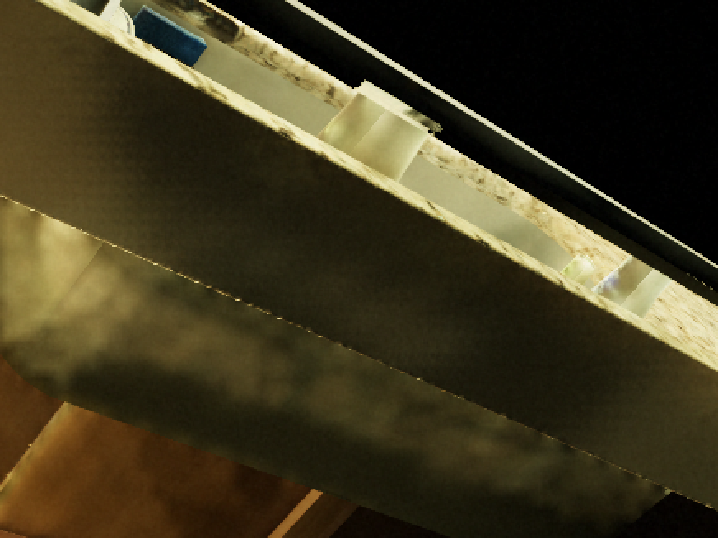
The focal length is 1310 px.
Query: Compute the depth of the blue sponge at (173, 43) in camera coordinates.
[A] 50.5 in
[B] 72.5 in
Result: A
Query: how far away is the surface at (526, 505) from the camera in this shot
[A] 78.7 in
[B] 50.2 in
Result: B
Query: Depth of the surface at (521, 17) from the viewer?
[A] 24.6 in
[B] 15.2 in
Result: A
